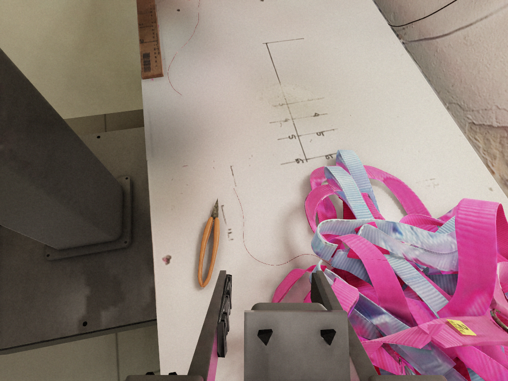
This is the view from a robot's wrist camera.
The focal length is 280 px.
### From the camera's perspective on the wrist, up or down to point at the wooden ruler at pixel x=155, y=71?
Up.

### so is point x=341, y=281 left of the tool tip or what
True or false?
False.

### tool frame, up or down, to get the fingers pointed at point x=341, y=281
Down.

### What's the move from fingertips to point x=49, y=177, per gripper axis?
Left by 12.5 in, then up by 0.5 in, then forward by 10.0 in.

